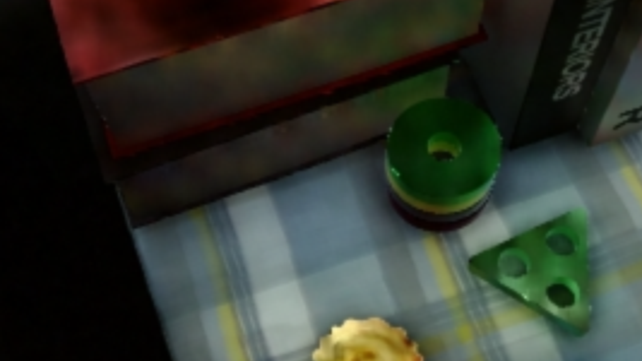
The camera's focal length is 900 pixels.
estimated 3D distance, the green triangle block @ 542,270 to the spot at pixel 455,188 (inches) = 1.9
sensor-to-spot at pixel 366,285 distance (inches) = 14.4
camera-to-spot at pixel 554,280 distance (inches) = 14.0
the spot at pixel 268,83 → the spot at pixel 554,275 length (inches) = 5.3
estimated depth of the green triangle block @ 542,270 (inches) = 14.0
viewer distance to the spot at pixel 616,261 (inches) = 14.4
